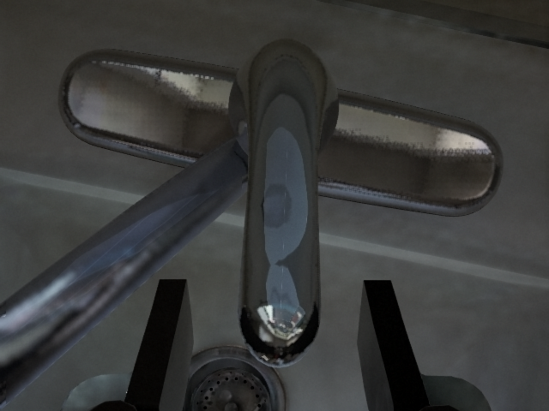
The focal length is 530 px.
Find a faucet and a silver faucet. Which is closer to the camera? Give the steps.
Faucet: pixel (200, 187), depth ≈ 23.0 cm
Silver faucet: pixel (414, 139), depth ≈ 29.1 cm
Compare the depths: 23.0 < 29.1
Closer: faucet
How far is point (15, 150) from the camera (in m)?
0.31
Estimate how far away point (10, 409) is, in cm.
49.8
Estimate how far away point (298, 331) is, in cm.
11.8
